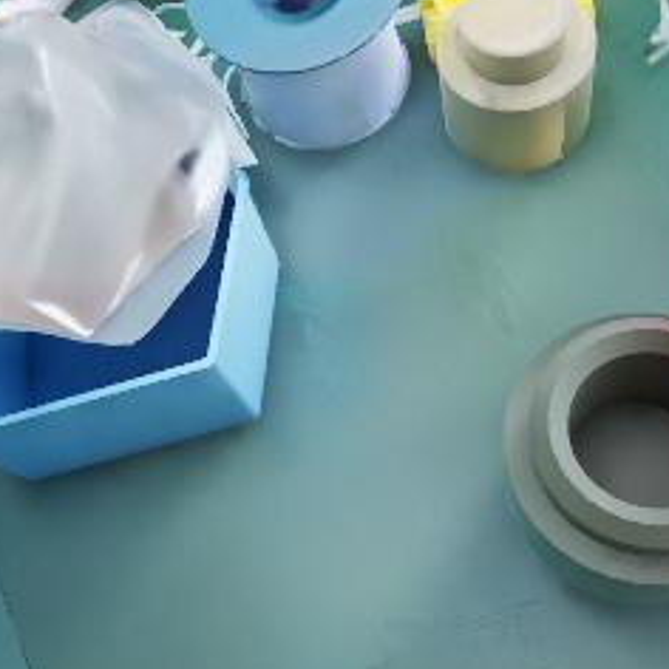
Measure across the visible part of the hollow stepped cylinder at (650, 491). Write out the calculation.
Real size ≈ 16.2 cm
Opposite edges: (650, 315), (650, 603)
Apparent size = 603 − 315 = 288 px
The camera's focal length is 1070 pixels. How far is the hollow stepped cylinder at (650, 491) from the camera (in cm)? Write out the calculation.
Distance = focal length × real size ÷ apparent size = 1070 × 16.2 ÷ 288 = 60.2 cm
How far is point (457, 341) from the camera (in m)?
0.760
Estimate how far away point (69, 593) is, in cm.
75.8
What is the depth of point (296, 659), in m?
0.705
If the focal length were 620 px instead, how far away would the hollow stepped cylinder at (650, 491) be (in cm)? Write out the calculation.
Distance = focal length × real size ÷ apparent size = 620 × 16.2 ÷ 288 = 34.9 cm
